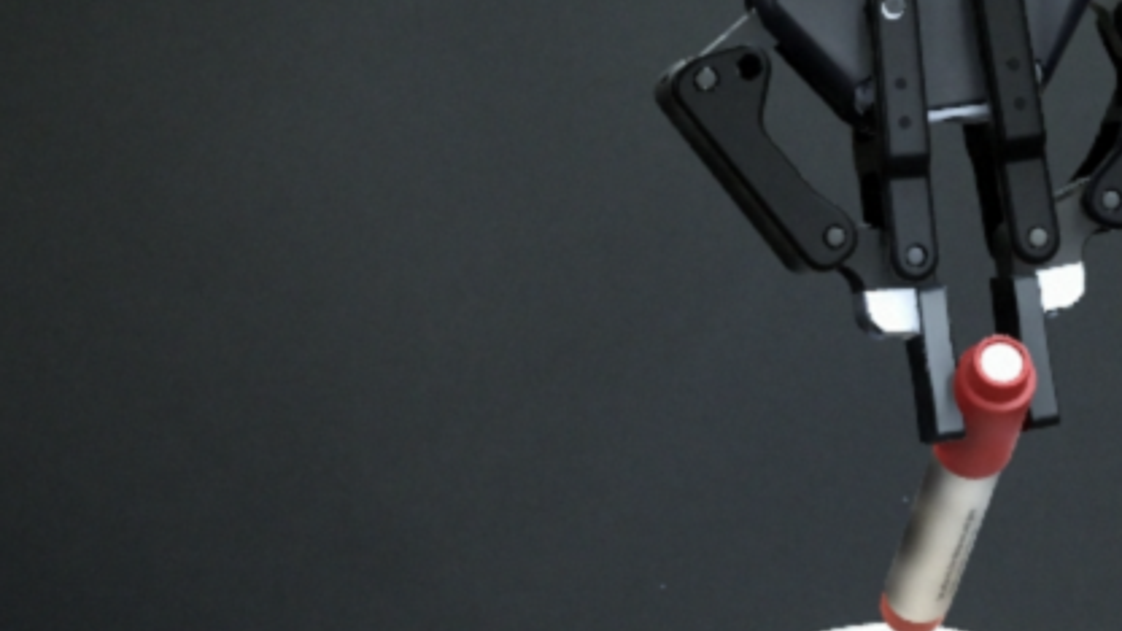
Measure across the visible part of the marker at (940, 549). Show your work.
Real size: about 1.7 cm
Opposite edges: (901, 535), (968, 560)
Size in pixels = sqrt((968 - 901)^2 + (560 - 535)^2) = 72 px
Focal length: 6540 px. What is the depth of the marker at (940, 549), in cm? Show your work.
Depth = focal length * real size / size in pixels = 6540 * 1.7 / 72 = 154.4 cm
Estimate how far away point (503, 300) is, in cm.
203.8
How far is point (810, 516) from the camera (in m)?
1.943
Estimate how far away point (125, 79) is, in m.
2.145
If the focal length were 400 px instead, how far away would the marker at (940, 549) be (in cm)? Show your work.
Depth = focal length * real size / size in pixels = 400 * 1.7 / 72 = 9.4 cm
